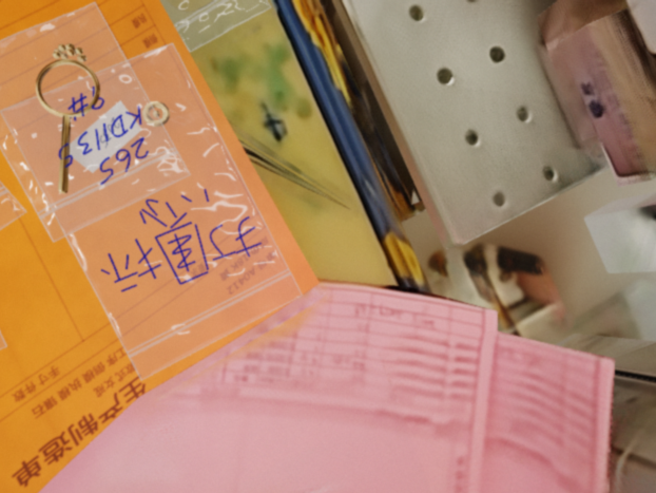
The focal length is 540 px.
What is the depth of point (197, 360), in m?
0.191
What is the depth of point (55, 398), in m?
0.178
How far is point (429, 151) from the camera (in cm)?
19.5
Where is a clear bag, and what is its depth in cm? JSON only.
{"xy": [226, 267], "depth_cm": 18.8}
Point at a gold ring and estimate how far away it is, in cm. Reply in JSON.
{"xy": [68, 122], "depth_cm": 17.9}
